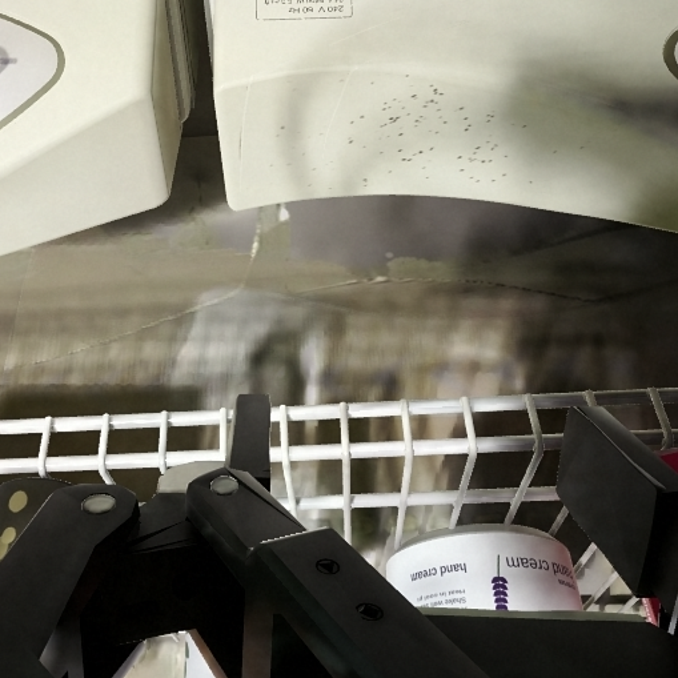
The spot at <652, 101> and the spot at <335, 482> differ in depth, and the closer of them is the spot at <652, 101>.
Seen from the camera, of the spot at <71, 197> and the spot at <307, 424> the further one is the spot at <307, 424>.
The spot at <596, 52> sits forty-four centimetres from the camera.
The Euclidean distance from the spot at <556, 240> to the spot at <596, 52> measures thirty-seven centimetres.
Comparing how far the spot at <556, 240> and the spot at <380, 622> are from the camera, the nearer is the spot at <380, 622>.
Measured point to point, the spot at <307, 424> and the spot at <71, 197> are thirty-one centimetres apart.
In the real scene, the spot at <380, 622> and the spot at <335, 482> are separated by fifty-eight centimetres, point to point.
